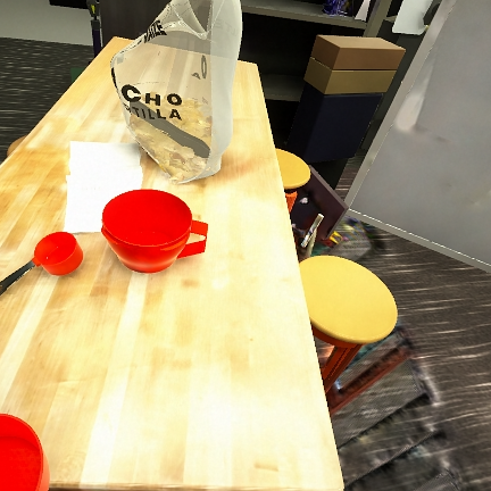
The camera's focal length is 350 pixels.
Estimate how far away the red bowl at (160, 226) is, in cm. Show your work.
Physical size ≈ 14.0 cm
Edges: (110, 246), (190, 210)
Size in pixels = √((190 − 110)² + (246 − 210)²) = 88 px
Depth = focal length × physical size / size in pixels = 350 × 14.0 / 88 = 55.7 cm
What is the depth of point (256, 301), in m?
0.549
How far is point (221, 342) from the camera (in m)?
0.488
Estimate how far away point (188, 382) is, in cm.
44.0
